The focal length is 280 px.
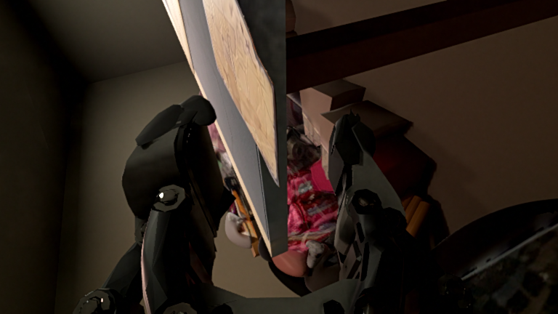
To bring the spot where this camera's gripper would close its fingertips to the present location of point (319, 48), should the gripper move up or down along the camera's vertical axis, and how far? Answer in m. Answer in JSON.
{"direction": "up", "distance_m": 0.145}

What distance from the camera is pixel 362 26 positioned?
0.446 metres

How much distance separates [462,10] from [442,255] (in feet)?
2.990

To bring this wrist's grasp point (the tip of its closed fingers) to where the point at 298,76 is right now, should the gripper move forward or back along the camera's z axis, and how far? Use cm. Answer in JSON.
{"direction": "forward", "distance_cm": 28.4}

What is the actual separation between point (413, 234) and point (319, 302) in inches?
47.38

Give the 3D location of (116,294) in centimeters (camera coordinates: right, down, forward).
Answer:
(-4.5, 3.8, 7.6)

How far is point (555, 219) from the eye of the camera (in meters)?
0.683

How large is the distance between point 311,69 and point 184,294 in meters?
0.394

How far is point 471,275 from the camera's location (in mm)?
872

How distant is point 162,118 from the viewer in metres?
0.092

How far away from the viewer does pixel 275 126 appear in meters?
0.137

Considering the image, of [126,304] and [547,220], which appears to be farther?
[547,220]

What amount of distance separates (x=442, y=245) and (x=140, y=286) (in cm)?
124.6

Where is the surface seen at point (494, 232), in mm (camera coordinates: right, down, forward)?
(650, 227, 837)

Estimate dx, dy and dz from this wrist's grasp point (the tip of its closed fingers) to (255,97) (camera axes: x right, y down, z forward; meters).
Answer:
(-0.011, -0.019, 0.024)

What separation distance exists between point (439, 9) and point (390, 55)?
0.126m

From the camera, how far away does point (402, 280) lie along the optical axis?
65 mm

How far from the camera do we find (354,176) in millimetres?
102

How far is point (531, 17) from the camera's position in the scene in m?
0.548

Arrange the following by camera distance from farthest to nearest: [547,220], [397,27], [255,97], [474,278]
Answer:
[474,278], [547,220], [397,27], [255,97]

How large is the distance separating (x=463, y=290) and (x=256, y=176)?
0.199 meters

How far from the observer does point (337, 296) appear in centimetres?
6.7

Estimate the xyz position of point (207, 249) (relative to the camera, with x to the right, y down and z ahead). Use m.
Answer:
(-0.026, 0.034, 0.101)

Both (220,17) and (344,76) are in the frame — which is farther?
(344,76)

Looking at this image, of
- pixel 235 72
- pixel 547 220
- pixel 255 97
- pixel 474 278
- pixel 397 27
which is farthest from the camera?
pixel 474 278

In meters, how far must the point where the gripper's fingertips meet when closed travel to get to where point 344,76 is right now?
0.359

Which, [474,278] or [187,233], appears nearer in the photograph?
[187,233]
